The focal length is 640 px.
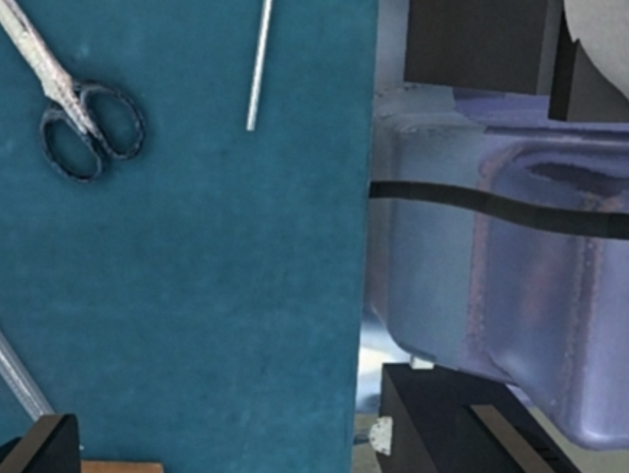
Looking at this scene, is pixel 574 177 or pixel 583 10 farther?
pixel 574 177

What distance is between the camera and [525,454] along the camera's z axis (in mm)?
119

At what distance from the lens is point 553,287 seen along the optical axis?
1.620 ft

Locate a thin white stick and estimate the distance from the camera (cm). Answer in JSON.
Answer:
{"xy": [268, 0], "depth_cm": 38.8}

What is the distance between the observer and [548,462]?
12.5 cm

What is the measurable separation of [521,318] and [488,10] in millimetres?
251

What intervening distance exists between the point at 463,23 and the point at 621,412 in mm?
335

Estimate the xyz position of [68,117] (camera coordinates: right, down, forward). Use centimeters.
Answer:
(-15.4, -7.4, 38.8)

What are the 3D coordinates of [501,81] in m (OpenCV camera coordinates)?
(0.137, -0.115, 0.488)

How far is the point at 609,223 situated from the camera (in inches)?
12.33

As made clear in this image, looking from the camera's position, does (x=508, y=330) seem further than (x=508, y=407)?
No

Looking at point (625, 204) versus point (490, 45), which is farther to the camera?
point (490, 45)

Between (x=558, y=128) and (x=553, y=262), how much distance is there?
0.140m

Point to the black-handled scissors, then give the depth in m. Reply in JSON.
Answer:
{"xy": [12, 16], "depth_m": 0.371}

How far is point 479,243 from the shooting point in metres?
0.618

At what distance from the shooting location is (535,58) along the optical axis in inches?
17.11

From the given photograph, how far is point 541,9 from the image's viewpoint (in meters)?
0.427

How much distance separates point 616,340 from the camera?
455mm

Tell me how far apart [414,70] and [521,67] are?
0.867ft
